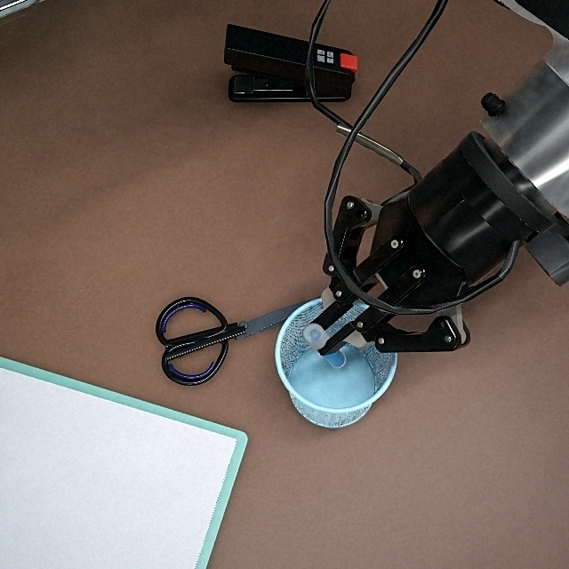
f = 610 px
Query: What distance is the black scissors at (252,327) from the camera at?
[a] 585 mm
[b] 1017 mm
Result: a
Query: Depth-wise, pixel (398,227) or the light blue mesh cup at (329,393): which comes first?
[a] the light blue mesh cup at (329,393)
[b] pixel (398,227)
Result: b
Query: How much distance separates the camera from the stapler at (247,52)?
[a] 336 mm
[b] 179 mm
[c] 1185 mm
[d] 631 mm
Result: d
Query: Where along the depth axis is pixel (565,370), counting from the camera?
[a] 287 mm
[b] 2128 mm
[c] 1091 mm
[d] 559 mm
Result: d
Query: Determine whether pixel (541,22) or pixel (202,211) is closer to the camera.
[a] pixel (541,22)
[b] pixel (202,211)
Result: a
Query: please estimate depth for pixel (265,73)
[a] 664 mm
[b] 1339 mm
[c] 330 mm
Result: a
